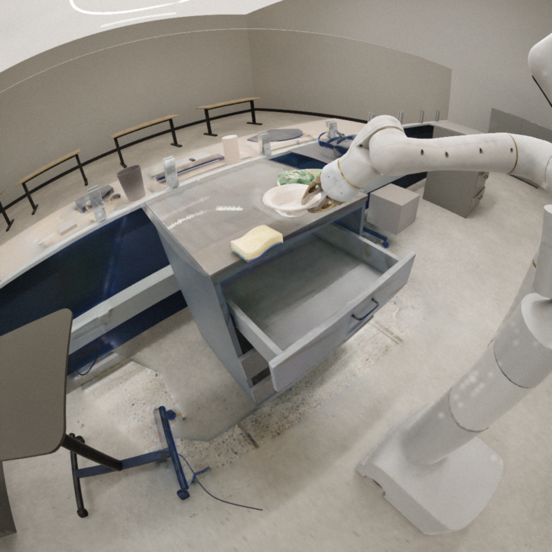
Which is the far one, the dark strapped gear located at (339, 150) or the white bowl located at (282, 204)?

dark strapped gear

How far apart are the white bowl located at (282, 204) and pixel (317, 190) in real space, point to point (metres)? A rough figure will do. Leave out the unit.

0.16

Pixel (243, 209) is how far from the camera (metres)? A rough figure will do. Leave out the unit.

0.84

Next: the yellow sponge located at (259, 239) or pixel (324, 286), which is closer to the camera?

yellow sponge located at (259, 239)

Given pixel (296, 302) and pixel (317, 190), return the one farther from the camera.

pixel (296, 302)

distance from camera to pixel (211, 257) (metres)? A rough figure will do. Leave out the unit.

0.67

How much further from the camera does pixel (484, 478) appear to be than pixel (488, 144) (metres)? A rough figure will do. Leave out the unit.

0.21

